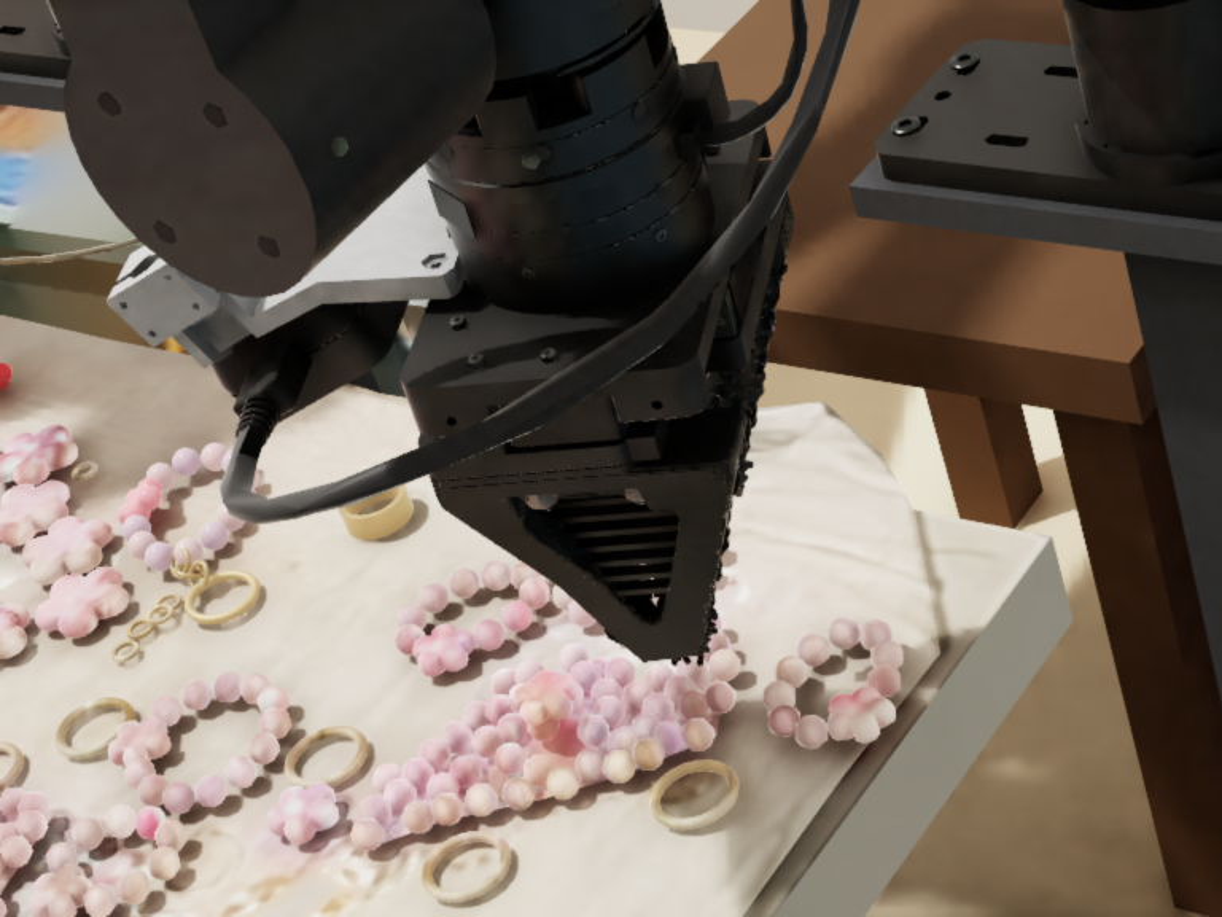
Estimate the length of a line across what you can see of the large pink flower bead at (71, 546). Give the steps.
Physical size ~ 2.7 cm
Edges: (28, 568), (111, 527)
Apparent size = sqrt((111 - 28)**2 + (568 - 527)**2) = 93 px
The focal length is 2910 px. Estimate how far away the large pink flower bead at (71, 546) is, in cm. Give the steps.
Depth = focal length * physical size / apparent size = 2910 * 2.7 / 93 = 84.5 cm
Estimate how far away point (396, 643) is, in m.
0.789
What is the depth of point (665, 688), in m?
0.744
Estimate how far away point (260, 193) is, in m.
0.521
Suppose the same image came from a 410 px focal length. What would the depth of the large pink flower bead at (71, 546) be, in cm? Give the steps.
Depth = focal length * physical size / apparent size = 410 * 2.7 / 93 = 11.9 cm
